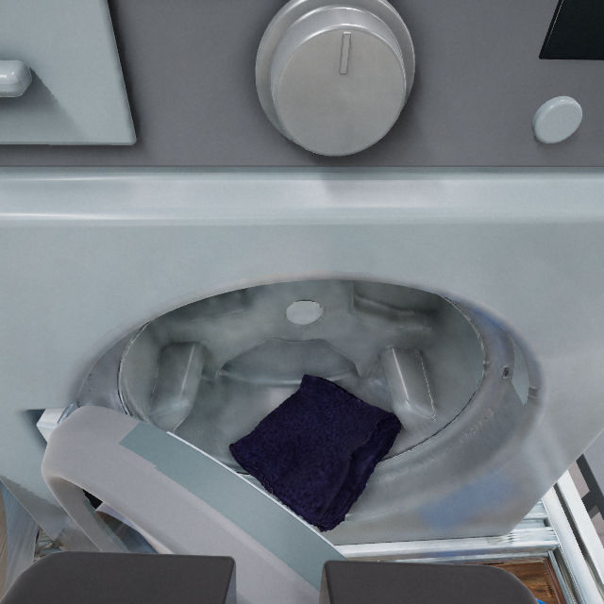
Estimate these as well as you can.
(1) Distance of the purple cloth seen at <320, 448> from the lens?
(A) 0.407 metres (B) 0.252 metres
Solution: (A) 0.407 metres
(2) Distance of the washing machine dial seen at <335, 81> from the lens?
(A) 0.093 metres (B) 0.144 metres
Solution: (B) 0.144 metres
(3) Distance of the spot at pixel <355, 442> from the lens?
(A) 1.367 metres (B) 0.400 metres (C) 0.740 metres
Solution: (B) 0.400 metres
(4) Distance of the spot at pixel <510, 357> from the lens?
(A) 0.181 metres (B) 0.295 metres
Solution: (B) 0.295 metres
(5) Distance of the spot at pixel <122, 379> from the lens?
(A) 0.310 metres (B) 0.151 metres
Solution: (A) 0.310 metres
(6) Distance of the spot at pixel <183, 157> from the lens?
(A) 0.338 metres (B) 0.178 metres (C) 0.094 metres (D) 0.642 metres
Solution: (B) 0.178 metres
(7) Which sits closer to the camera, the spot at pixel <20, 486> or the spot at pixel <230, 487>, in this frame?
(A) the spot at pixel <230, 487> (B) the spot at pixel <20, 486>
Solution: (A) the spot at pixel <230, 487>
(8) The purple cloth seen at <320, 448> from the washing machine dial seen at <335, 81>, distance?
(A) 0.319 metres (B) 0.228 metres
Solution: (A) 0.319 metres
